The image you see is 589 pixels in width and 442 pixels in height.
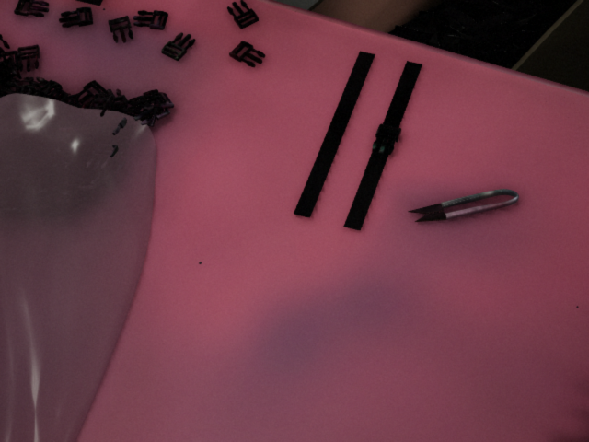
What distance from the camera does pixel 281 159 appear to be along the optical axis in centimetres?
140.4

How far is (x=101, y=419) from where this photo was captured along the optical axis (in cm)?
125.5

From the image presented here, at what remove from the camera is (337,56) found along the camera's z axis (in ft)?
4.841

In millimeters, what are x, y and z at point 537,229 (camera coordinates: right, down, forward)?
(229, 8, 1336)

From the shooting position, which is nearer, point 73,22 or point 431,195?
point 431,195

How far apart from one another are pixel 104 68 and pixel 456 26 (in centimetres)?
52.9

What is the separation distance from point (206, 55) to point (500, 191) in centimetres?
34.9

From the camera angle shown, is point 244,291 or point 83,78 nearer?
point 244,291

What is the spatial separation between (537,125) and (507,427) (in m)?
0.333

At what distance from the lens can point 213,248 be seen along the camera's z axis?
1350mm

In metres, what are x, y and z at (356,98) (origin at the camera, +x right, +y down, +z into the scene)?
(0.063, -0.124, 1.439)

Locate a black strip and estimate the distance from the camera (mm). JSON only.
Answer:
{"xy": [370, 175], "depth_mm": 1383}

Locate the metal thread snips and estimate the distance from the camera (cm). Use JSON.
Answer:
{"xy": [456, 201], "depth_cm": 135.3}

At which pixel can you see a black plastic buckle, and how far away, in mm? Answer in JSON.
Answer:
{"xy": [45, 9], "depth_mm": 1537}

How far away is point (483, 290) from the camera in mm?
1303

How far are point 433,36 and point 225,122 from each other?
1.495ft

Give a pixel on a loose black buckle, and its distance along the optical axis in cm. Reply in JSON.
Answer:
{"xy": [77, 17], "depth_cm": 152.5}

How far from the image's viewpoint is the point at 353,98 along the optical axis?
56.65 inches

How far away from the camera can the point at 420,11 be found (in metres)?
1.845

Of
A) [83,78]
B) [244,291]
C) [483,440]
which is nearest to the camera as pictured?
[483,440]

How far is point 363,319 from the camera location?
4.247 feet
